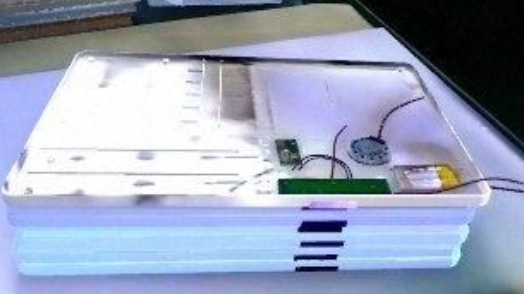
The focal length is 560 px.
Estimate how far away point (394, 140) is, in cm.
39.2
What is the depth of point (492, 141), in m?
0.487
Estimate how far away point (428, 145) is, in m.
0.390
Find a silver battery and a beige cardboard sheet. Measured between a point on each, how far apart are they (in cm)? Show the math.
Silver battery: pixel (402, 172), depth ~ 35.2 cm
Beige cardboard sheet: pixel (52, 54), depth ~ 52.8 cm
Gap in the image plane ~ 31.4 cm
Depth gap = 52.8 - 35.2 = 17.6 cm
Distance = sqrt(gap in the image plane**2 + depth gap**2) = sqrt(31.4**2 + 17.6**2) = 36.0 cm
